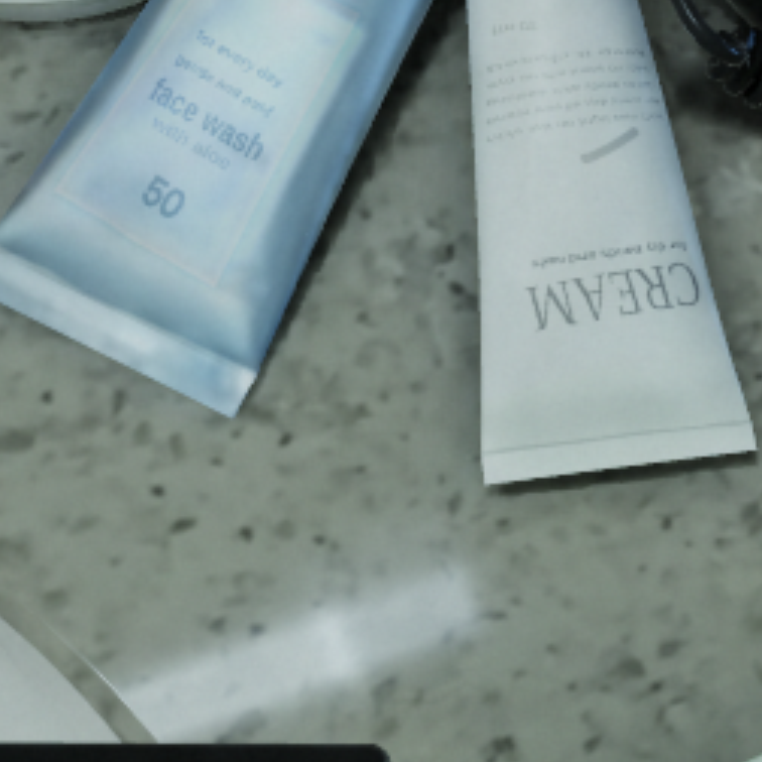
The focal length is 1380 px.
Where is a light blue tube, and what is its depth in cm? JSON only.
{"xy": [246, 119], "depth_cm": 23.8}
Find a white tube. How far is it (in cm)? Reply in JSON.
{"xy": [563, 267], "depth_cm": 22.9}
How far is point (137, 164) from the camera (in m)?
0.239
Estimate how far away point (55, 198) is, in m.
0.240
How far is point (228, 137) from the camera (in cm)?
23.8
